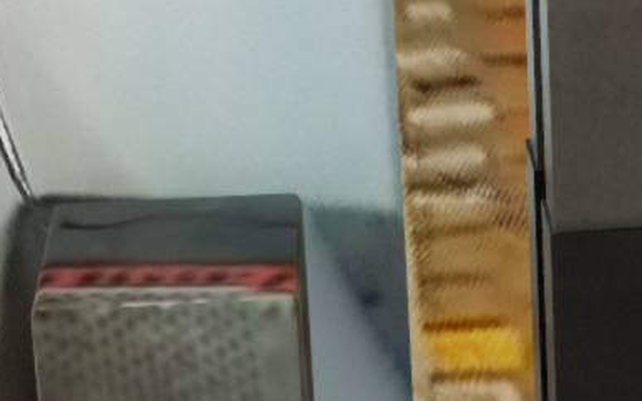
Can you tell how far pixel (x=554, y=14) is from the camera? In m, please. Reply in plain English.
1.78 m from the camera.

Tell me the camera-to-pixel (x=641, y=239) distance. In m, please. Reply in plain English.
About 1.82 m from the camera.

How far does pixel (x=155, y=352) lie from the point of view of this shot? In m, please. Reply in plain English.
I'd estimate 2.72 m.

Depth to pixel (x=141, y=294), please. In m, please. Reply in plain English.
It's about 2.72 m away.

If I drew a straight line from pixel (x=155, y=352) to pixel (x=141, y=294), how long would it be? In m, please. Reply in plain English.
I'd say 0.04 m.

